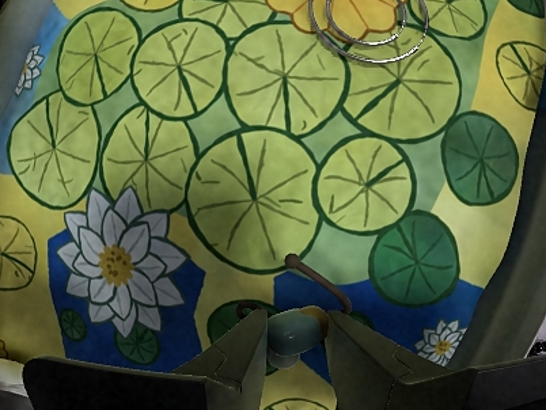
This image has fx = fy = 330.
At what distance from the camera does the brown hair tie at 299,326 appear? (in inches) 3.7 in
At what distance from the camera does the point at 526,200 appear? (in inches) 4.4 in
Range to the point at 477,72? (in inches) 4.4 in
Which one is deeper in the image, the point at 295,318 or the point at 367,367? the point at 295,318
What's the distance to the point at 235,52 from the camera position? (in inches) 4.9 in
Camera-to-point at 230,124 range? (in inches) 5.0 in
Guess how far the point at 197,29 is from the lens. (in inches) 4.9 in
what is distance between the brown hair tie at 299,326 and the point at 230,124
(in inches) 3.1 in
